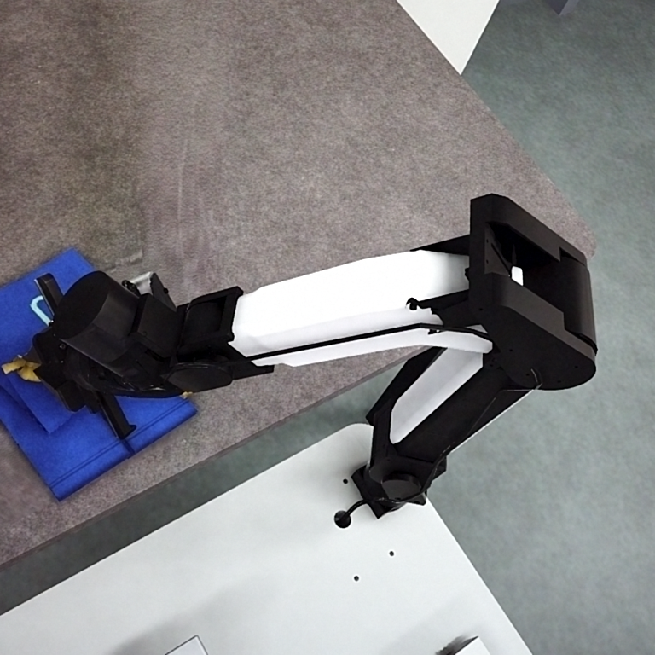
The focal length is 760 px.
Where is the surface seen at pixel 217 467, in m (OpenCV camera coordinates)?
(-0.231, 0.293, 1.583)

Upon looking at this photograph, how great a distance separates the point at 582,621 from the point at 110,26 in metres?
1.462

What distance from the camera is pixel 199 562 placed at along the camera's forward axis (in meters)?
0.756

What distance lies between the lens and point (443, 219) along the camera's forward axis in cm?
106.1

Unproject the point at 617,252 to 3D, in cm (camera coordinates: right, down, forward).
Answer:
(83.8, -21.8, 219.0)

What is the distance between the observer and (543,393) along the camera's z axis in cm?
188.1

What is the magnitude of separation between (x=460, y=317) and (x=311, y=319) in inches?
4.04

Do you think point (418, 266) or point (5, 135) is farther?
point (5, 135)

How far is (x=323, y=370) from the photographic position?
2.938 ft

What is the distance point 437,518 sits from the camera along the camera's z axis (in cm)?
84.1

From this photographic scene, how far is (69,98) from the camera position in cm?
100.2

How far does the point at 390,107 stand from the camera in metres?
1.146

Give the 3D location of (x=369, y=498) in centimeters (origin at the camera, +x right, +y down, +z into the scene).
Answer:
(4.6, 18.5, 81.9)

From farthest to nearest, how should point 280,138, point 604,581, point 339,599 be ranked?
point 604,581, point 280,138, point 339,599

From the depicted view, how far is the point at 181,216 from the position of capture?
95.4cm

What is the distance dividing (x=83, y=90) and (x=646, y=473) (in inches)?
60.32

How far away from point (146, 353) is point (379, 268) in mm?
212

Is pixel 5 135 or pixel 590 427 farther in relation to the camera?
pixel 590 427

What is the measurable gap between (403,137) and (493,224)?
65.2 centimetres

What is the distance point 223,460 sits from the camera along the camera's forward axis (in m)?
1.594

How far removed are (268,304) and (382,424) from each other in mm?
227

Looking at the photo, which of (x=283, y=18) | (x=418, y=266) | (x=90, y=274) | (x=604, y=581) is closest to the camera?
(x=418, y=266)

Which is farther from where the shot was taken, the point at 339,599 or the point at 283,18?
the point at 283,18
